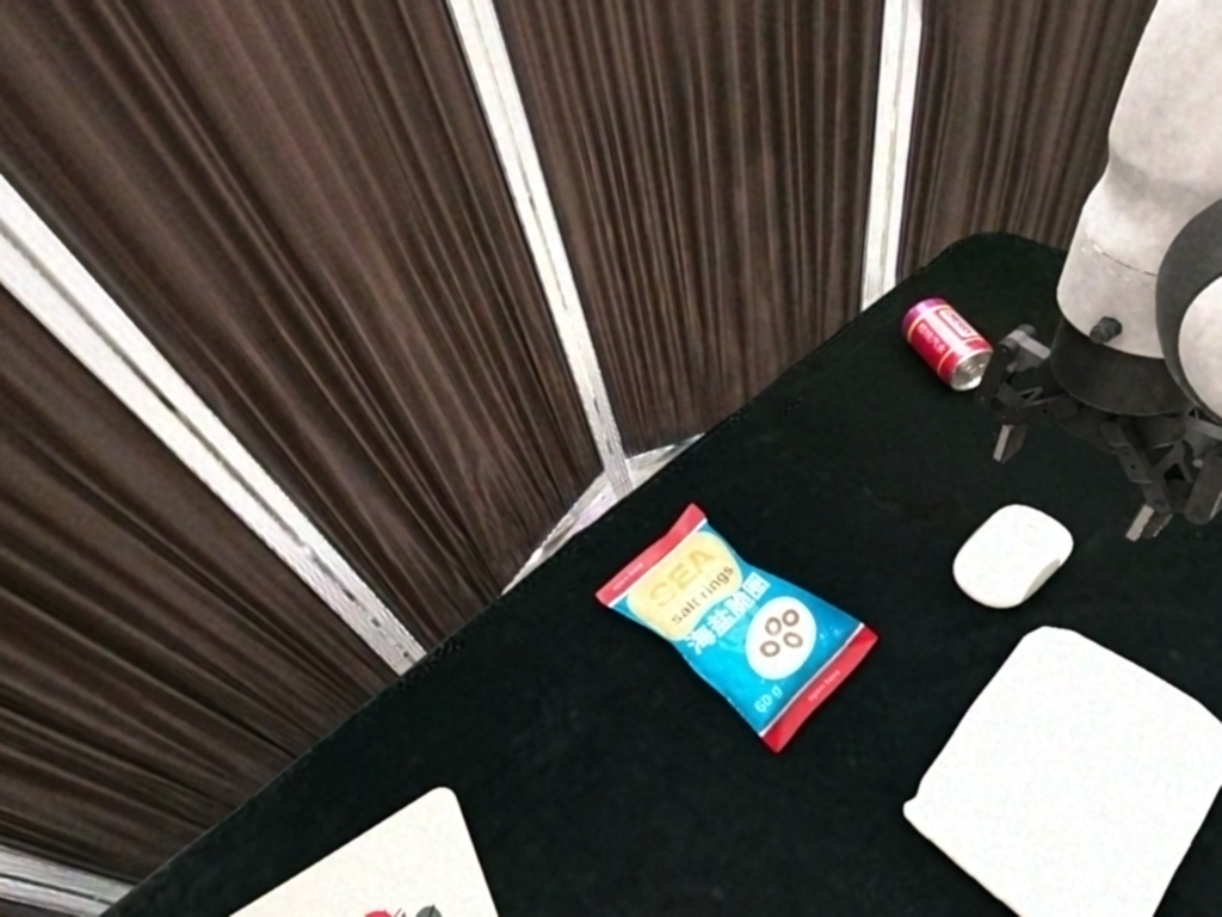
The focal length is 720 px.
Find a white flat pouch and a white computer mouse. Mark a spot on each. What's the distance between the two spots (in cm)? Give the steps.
White flat pouch: pixel (1047, 835), depth ≈ 45.1 cm
White computer mouse: pixel (1011, 565), depth ≈ 55.5 cm
Offset across the image ≈ 15.8 cm
Depth offset = 55.5 - 45.1 = 10.4 cm
Distance = √(offset across the image² + depth offset²) = √(15.8² + 10.4²) = 18.9 cm
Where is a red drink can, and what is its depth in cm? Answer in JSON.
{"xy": [949, 352], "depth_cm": 68.7}
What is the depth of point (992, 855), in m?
0.45
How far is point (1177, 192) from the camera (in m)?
0.29
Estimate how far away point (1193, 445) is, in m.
0.39
